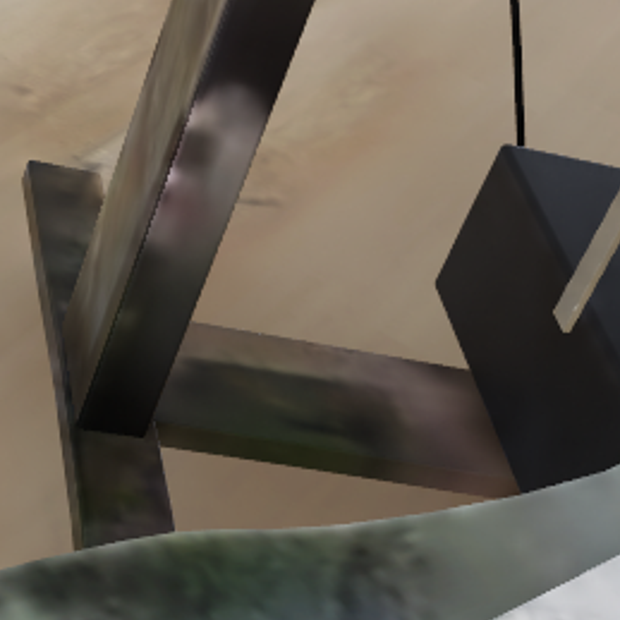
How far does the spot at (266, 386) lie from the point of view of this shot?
4.8 feet

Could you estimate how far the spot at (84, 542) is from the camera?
4.0 feet

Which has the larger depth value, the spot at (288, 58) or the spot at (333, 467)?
The spot at (333, 467)

